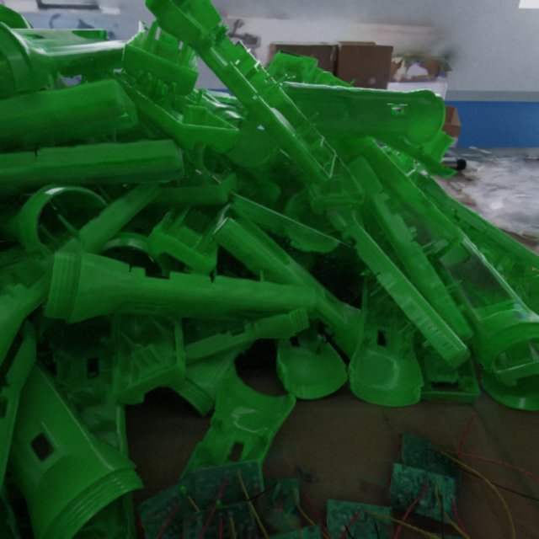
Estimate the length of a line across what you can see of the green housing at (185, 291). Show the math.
Actual size ≈ 15.9 cm
Edges: (50, 287), (314, 295)
Size in the image = √((314 − 50)² + (295 − 287)²) = 264 px
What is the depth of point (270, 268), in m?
0.291
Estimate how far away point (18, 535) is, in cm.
19.1
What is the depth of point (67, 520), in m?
0.185
